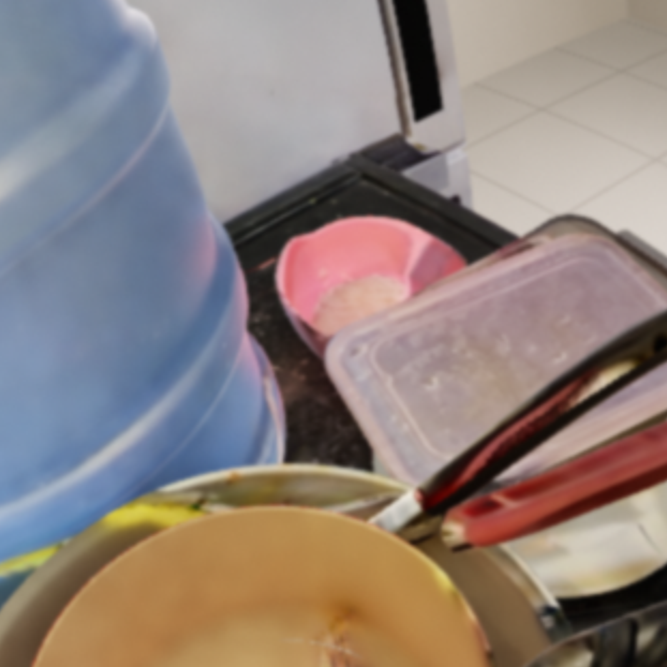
**How far away from the viewer does the pink bowl located at <350, 245> sit? Use a full sentence.**
The pink bowl located at <350, 245> lies at roughly 59.8cm from the camera.

**Is it more than 18cm from the camera to pixel <7, 352>? Yes or no?**
yes

**Find the distance between the red handled utensil located at <485, 517> and the camera. Use a full sentence.**
The distance from the camera to the red handled utensil located at <485, 517> comes out to 28.5cm.

**Next, the distance between the red handled utensil located at <485, 517> and the pink bowl located at <350, 245>. Use a full sentence.**
The estimated distance from the pink bowl located at <350, 245> to the red handled utensil located at <485, 517> is 34.3cm.

**If I drew a straight line from pixel <1, 65> to pixel <46, 256>, how long would it be? Tell me briefly.**
The straight-line distance between pixel <1, 65> and pixel <46, 256> is 7.2cm.

**What's the distance between pixel <28, 363> and pixel <7, 352>? Tell me briefly.**
The straight-line distance between pixel <28, 363> and pixel <7, 352> is 1.1cm.

